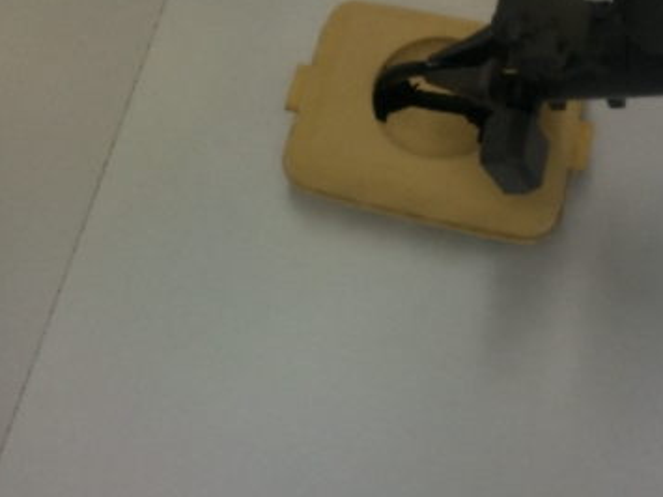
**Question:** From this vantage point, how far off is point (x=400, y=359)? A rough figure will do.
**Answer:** 67 centimeters

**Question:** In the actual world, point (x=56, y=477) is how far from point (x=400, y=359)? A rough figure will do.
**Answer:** 30 centimeters

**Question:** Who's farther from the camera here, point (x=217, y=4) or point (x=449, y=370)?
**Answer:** point (x=217, y=4)

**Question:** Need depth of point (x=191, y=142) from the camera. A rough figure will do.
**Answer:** 75 centimeters

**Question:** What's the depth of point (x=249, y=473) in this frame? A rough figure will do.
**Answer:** 64 centimeters

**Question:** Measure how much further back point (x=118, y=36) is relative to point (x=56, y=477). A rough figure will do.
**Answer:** 16 centimeters

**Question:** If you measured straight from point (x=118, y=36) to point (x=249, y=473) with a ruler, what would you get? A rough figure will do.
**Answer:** 46 centimeters

